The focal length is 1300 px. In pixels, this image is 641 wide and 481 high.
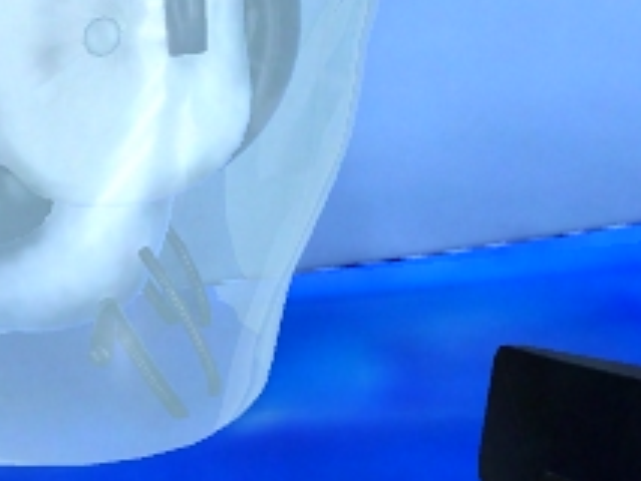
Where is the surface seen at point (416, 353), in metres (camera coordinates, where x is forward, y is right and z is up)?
(0.223, 0.016, -0.019)

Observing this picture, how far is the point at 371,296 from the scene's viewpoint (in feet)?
0.829

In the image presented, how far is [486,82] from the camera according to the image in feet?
0.812

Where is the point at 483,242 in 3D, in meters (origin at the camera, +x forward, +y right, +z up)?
(0.250, 0.029, -0.001)

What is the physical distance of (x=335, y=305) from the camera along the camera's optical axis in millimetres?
250

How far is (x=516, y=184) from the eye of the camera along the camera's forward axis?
0.820 ft

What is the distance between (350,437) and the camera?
0.195 meters

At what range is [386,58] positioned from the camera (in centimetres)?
24.6

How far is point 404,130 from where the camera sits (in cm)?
24.9

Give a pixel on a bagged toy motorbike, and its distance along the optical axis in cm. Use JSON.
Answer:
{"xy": [46, 133], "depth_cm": 17.6}

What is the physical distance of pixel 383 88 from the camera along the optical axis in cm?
24.7
